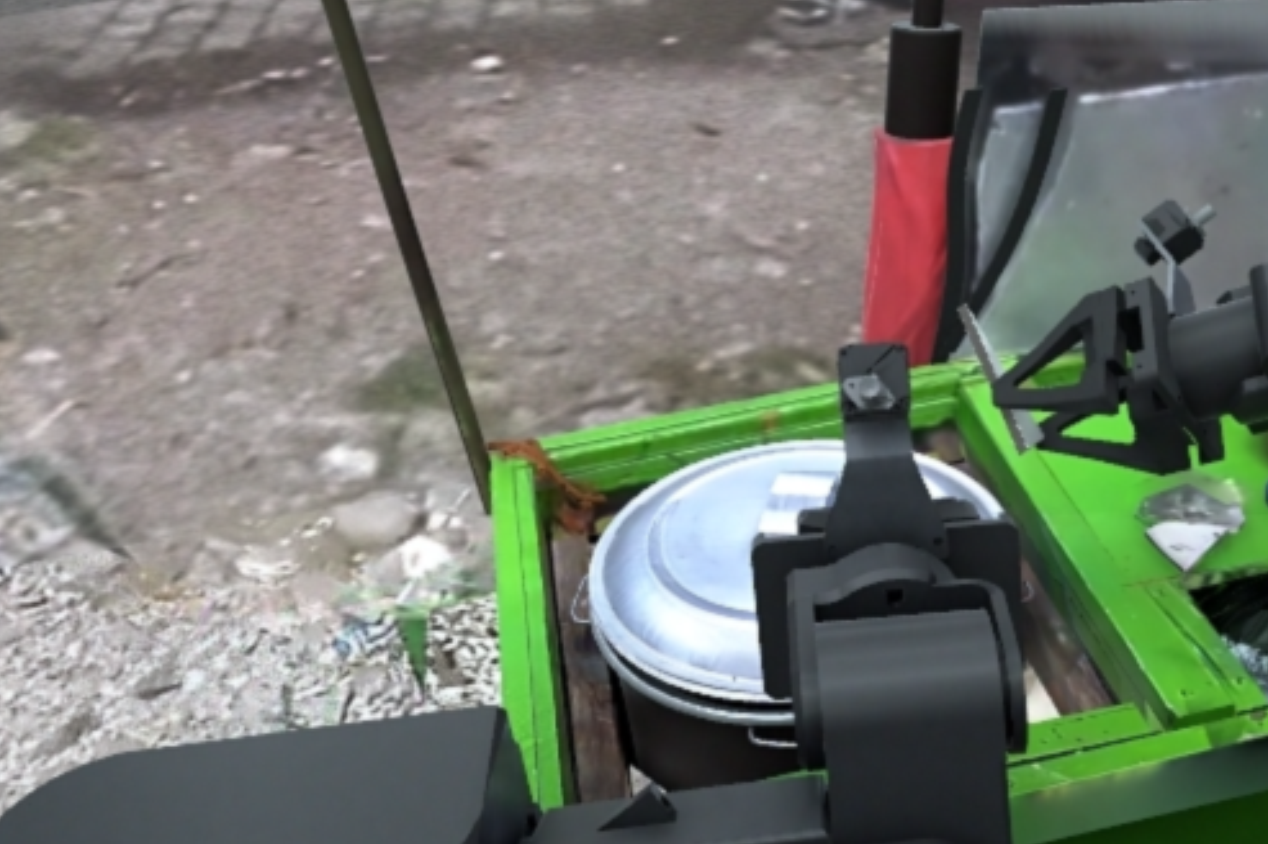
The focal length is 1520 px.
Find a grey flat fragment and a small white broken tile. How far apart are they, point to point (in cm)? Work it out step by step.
Grey flat fragment: at (1189, 500), depth ~ 98.2 cm
Small white broken tile: at (1199, 541), depth ~ 94.3 cm
Offset in the image plane ~ 2.4 cm
Depth offset = 98.2 - 94.3 = 3.9 cm
Distance = sqrt(offset in the image plane**2 + depth offset**2) = sqrt(2.4**2 + 3.9**2) = 4.6 cm
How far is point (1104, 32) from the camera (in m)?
1.193
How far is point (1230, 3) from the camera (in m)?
1.215
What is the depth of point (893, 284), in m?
1.213
